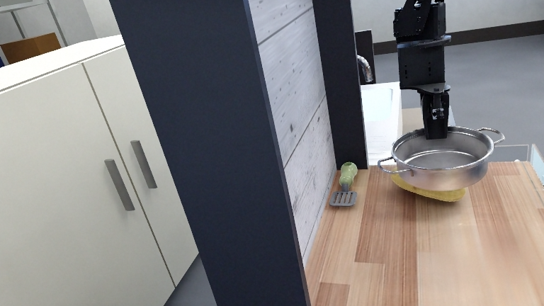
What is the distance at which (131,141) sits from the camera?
3.186ft

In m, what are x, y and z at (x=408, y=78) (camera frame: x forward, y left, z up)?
(0.420, -0.149, 0.082)

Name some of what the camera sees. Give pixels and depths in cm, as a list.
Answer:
- silver pot (467, 151): 43.3 cm

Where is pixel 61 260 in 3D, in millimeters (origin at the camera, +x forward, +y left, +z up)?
(774, 424, -217)

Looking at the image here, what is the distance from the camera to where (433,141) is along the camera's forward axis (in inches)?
17.78

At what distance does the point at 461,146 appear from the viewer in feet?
1.44

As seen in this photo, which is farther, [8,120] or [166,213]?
[166,213]

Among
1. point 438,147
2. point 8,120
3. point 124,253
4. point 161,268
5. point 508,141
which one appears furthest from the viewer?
point 508,141

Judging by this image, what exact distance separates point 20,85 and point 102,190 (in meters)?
0.28

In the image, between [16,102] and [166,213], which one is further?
[166,213]

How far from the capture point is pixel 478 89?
2.12 m

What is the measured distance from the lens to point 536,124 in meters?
1.65

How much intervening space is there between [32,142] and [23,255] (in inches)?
8.24

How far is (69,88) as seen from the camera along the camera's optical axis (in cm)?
80.6

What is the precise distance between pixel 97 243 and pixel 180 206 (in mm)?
329

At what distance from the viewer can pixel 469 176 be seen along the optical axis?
1.222 feet

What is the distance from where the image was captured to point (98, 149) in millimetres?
874

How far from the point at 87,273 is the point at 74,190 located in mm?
183
